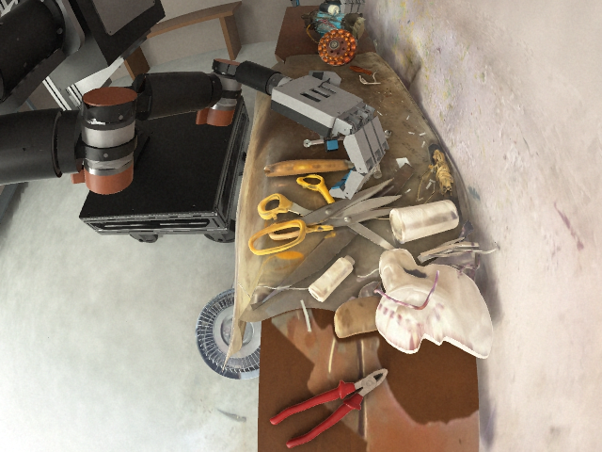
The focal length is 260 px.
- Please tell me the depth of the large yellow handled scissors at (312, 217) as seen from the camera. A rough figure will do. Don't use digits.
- Forty-five centimetres
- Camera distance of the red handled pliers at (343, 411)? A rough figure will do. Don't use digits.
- Thirty centimetres
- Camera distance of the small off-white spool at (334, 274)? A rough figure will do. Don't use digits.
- Thirty-nine centimetres
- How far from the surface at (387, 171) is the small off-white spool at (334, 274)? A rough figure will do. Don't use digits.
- Twenty-five centimetres
